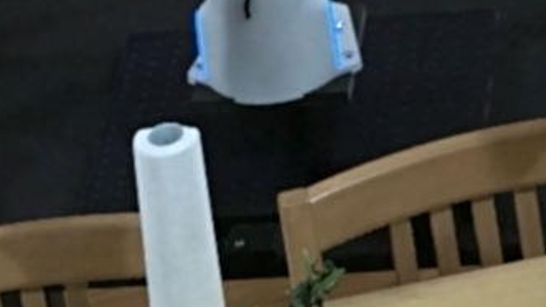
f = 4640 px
Input: what depth is the surface at (x=18, y=146) at
Reply in plain English.
Output: Approximately 5.18m.
Input: Does the surface at (x=121, y=292) fall at a range of less than 3m from the camera?
Output: No
Input: Let me know the depth of the surface at (x=345, y=177). Reply in plain English.
Output: The camera is 4.73m from the surface at (x=345, y=177).
Input: How far does the surface at (x=312, y=122) lie from the point of view of this shot? Reply in plain English.
Output: It's roughly 5.08m from the lens.
